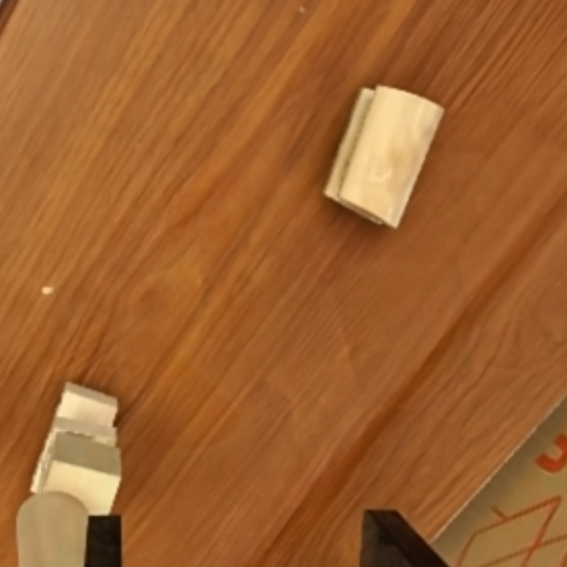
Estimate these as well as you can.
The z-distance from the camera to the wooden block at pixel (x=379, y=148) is 33.2 cm.
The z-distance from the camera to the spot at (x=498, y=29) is 36.5 cm.
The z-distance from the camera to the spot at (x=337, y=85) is 35.3 cm.
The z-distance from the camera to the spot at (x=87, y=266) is 34.3 cm.
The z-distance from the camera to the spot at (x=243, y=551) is 39.8 cm.
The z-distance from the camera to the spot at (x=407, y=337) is 38.9 cm.
